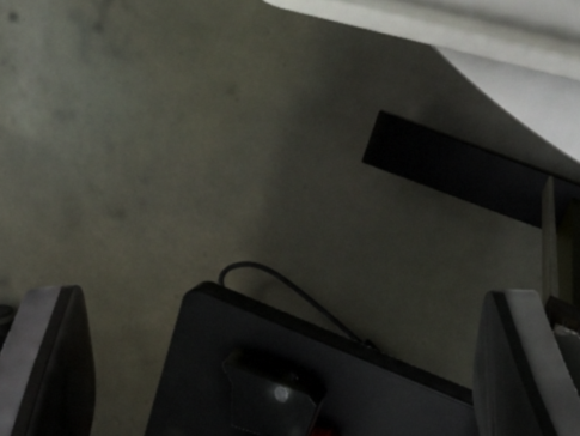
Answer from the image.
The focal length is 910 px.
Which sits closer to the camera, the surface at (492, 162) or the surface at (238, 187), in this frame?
the surface at (492, 162)
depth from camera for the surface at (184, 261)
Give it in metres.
~1.43 metres
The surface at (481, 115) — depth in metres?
~1.23 metres
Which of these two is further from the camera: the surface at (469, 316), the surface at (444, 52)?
the surface at (469, 316)
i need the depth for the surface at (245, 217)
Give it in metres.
~1.38 metres
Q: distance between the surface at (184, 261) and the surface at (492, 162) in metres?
~0.52 metres
